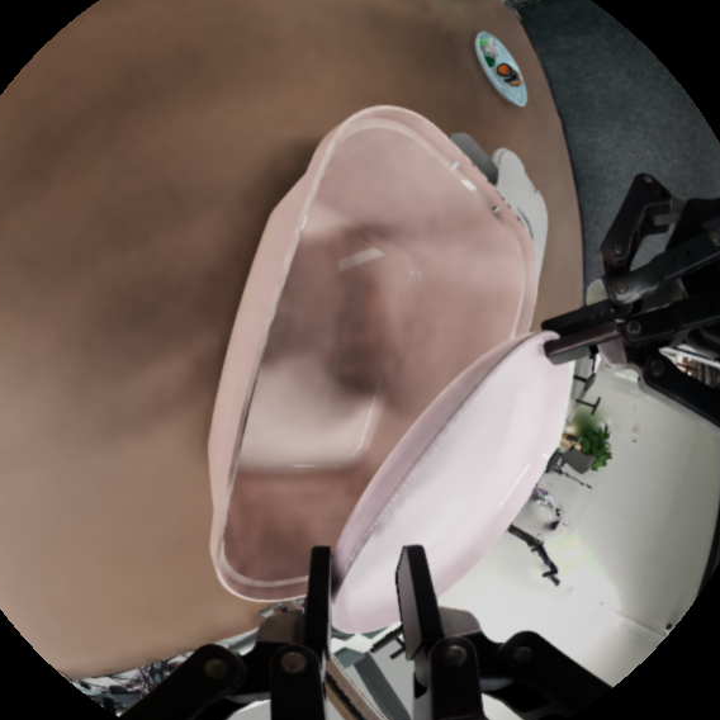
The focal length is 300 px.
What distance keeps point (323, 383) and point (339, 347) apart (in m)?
0.04

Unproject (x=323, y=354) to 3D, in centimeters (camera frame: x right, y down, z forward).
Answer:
(-3.6, -0.6, 29.2)

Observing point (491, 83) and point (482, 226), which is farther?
point (491, 83)

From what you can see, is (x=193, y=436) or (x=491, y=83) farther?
(x=491, y=83)

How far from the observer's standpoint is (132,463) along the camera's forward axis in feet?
0.67

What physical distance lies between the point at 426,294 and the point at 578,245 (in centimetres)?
80.0

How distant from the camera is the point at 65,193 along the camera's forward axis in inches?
4.68

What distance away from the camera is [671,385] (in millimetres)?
68

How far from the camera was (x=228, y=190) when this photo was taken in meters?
0.20

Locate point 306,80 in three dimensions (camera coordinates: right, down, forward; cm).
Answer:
(-5.0, -28.0, 19.9)

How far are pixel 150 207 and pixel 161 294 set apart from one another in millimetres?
73

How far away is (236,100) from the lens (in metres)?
0.17

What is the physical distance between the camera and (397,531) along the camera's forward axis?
118 millimetres

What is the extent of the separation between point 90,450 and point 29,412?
0.07 m

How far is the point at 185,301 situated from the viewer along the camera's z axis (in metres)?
0.21

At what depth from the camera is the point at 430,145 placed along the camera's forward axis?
144 millimetres

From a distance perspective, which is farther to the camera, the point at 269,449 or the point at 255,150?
the point at 269,449

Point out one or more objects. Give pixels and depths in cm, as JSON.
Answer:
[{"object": "pale pink plate", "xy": [453, 505], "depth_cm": 14.3}]
